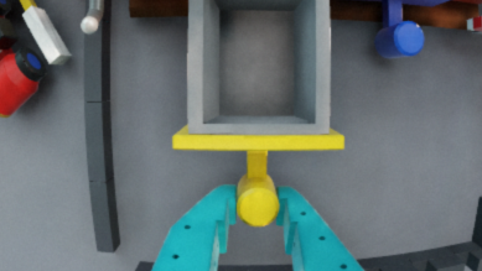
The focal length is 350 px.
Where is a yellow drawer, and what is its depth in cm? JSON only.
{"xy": [239, 29], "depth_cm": 11.2}
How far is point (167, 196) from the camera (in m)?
0.140
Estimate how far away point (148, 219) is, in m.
0.141
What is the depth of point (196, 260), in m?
0.073
